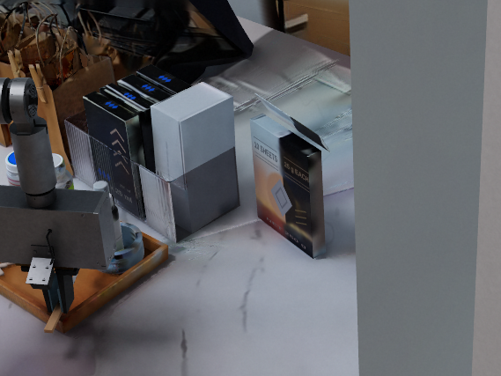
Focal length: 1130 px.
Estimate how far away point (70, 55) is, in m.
1.766
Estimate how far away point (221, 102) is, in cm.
153.1
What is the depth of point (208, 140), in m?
1.540
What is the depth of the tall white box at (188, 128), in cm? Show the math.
Actual span ~ 12.3 cm
Edge pixels: (154, 146), (233, 107)
Span in the image = sqrt((233 - 154)**2 + (146 - 107)**2) = 88 px
Distance from the camera = focal length * actual span / span in the image = 1130 * 12.3 / 88 = 157.9 cm
